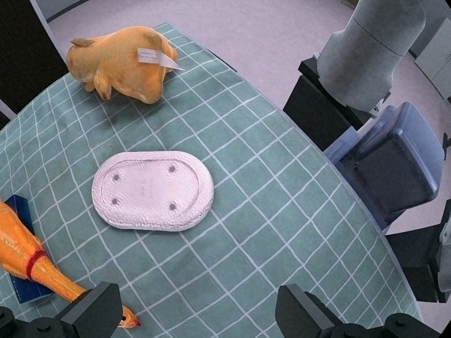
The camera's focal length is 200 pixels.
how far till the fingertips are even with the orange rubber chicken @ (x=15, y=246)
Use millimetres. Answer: Still 73 millimetres.
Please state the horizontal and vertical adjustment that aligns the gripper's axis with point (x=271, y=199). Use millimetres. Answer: Aligning the claw with point (x=271, y=199) in the gripper's frame takes 90 millimetres to the right and 32 millimetres up.
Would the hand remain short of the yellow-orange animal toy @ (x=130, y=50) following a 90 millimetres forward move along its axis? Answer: Yes
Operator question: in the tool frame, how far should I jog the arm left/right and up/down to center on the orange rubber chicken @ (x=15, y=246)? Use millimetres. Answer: To line the gripper up with the orange rubber chicken @ (x=15, y=246) in its own frame, it should move 222 millimetres to the left and 27 millimetres down.
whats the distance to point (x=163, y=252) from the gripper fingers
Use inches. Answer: 6.4 inches away.
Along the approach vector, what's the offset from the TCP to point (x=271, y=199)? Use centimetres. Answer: 17.0 centimetres ahead.
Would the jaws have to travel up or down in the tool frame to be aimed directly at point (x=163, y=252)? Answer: To aim directly at point (x=163, y=252), the end effector must shift, in its own frame, down.
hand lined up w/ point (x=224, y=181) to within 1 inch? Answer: No
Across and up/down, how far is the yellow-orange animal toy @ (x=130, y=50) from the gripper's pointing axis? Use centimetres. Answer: It's 9.4 centimetres to the left and 22.5 centimetres up.
